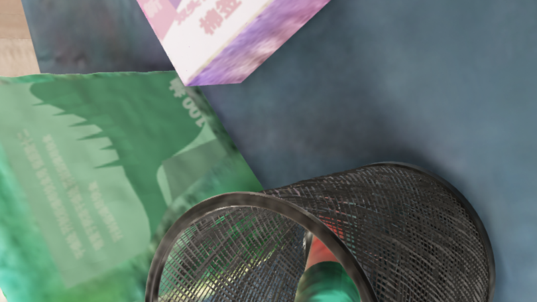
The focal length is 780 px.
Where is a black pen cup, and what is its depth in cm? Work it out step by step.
Position in the image: (437, 233)
Endpoints: (152, 259), (494, 259)
Apparent size = 494 - 152 = 342 px
True size: about 12.0 cm
Distance from the camera = focal length * true size / apparent size = 780 * 12.0 / 342 = 27.4 cm
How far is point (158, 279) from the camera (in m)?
0.24
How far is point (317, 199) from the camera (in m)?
0.23
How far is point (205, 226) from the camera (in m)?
0.25
